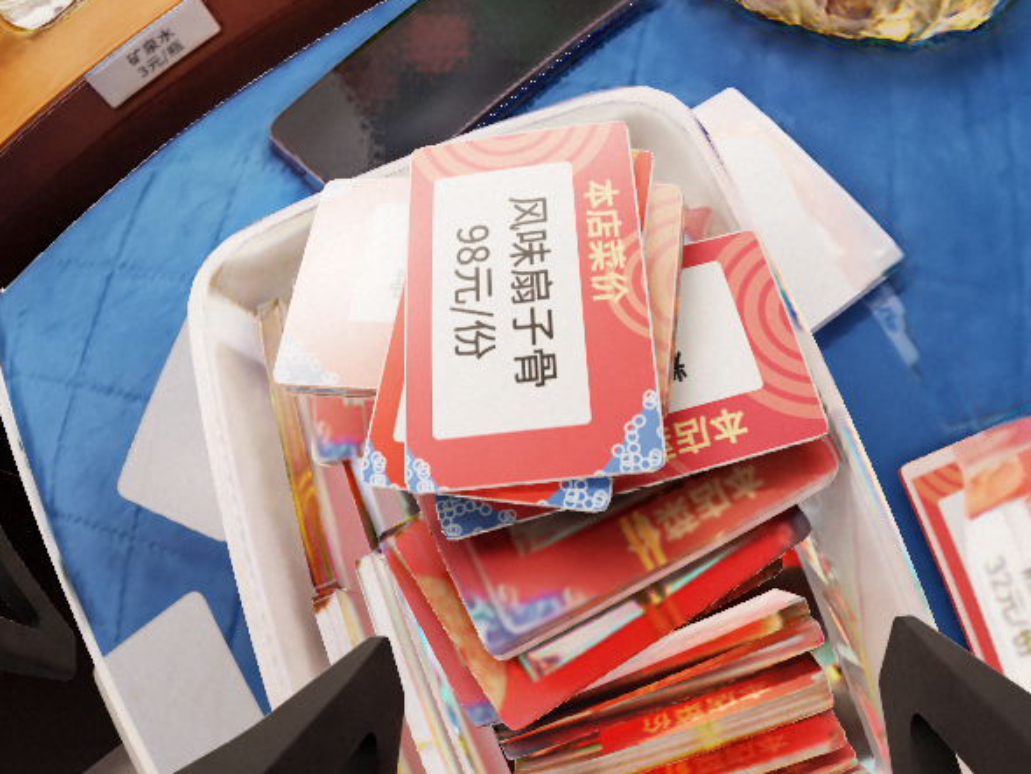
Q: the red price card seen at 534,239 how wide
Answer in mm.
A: Approximately 54mm.
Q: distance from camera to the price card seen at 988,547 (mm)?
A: Approximately 233mm.
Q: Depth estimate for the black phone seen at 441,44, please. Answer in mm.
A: Approximately 286mm.
